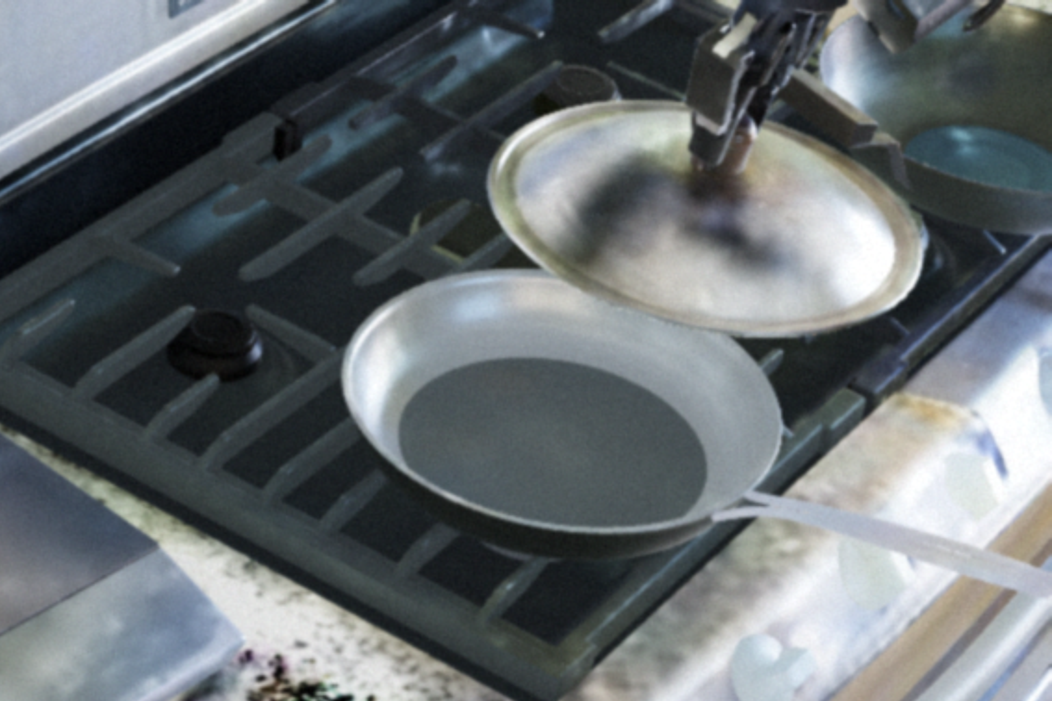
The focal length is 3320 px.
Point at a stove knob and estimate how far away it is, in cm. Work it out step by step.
Pixel: (776, 664)
Edges: (735, 647), (794, 691)
Span in the image = √((794 - 735)² + (691 - 647)²) = 74 px
Physical span ≈ 4.4 cm
Distance from the camera = focal length · physical span / span in the image = 3320 · 4.4 / 74 = 197.4 cm
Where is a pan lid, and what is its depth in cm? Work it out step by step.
Pixel: (817, 221)
Edges: (488, 186), (922, 251)
Span in the image = √((922 - 488)² + (251 - 186)²) = 439 px
Physical span ≈ 26.8 cm
Distance from the camera = focal length · physical span / span in the image = 3320 · 26.8 / 439 = 202.7 cm
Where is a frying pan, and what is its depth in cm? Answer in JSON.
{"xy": [644, 431], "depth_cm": 204.5}
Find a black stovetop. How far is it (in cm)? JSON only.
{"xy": [351, 76], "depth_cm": 237.4}
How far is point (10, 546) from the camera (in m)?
1.84
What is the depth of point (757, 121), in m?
2.01
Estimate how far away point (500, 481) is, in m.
1.99
